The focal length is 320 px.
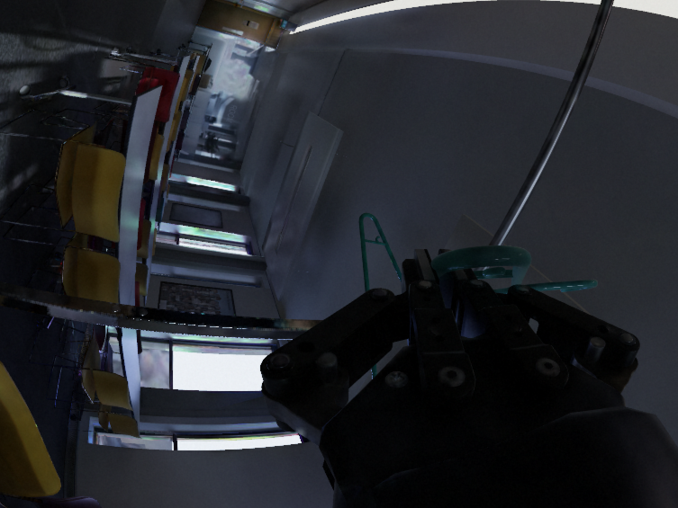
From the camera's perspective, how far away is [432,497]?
0.112 feet

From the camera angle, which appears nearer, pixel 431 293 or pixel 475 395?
pixel 475 395

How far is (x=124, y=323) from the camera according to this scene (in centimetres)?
36.8

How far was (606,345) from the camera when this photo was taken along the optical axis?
0.255ft

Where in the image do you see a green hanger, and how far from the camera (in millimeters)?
[384, 244], 632 millimeters

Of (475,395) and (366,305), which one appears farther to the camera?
(366,305)

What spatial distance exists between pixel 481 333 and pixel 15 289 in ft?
1.725

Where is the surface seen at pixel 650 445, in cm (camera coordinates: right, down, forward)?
(4.3, 2.8, 2.5)

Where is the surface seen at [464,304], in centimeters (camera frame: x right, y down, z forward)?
(4.8, 2.0, 11.8)

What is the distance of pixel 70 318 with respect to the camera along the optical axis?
1.088 ft

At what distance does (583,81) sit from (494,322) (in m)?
0.587

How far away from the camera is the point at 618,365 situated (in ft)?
0.244

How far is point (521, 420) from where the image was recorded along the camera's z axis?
6.1 cm

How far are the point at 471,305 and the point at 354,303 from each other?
4.2 cm

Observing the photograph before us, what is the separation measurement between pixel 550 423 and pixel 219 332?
455 millimetres

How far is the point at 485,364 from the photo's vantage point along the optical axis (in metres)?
0.081

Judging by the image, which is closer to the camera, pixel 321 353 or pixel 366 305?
pixel 321 353

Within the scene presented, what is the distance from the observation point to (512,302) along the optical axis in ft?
0.366
